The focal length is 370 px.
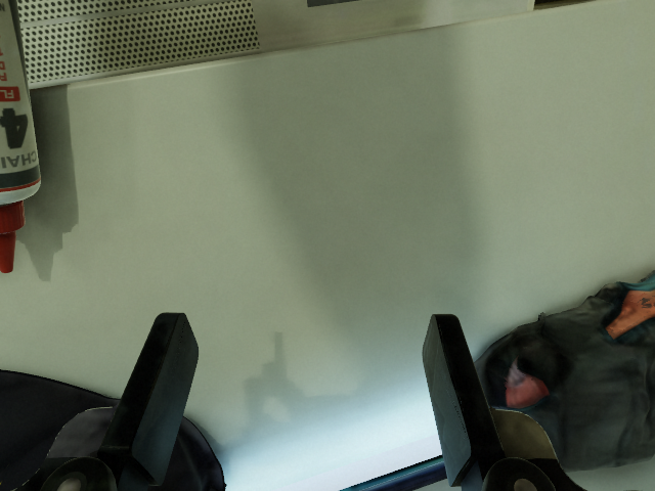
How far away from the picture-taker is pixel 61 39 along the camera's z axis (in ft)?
1.031

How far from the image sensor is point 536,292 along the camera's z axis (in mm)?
372

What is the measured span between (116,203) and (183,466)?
0.710 feet

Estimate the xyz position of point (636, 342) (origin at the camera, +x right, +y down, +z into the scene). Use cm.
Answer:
(30.3, 9.5, 35.9)

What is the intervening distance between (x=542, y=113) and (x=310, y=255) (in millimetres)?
205

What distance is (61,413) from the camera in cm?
27.7

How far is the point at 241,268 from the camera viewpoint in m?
0.273

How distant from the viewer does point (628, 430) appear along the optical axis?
0.361 m

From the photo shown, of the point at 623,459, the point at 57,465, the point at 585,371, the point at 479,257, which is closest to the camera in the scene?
the point at 57,465

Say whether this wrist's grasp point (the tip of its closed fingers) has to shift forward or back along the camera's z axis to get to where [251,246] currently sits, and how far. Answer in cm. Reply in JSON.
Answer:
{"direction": "forward", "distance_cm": 15.0}

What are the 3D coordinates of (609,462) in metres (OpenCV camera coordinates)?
(0.289, 0.223, 0.375)

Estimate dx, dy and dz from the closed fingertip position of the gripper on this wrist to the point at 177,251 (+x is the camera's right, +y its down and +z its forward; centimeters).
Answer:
(-9.8, -1.8, 13.7)

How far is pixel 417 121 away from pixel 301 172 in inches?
3.43

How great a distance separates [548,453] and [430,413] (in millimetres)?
392

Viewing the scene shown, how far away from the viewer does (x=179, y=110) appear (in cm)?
21.2

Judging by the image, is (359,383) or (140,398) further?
(359,383)

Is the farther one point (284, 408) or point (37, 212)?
point (284, 408)

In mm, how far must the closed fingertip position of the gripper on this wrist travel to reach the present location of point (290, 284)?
177

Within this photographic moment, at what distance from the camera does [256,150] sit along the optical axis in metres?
0.234

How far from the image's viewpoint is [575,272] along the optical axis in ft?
1.225

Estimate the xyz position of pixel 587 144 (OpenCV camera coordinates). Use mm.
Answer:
(213, -82, 299)

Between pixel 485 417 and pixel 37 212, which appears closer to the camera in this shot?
pixel 485 417

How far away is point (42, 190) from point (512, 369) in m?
0.421

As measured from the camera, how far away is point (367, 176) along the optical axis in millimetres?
263

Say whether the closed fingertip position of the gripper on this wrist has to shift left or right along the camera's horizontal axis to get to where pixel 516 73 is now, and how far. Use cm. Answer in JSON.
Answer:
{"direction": "right", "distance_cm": 13.6}

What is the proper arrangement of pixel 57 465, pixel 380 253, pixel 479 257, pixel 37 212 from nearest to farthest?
pixel 57 465, pixel 37 212, pixel 380 253, pixel 479 257

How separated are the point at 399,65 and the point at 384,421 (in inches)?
14.29
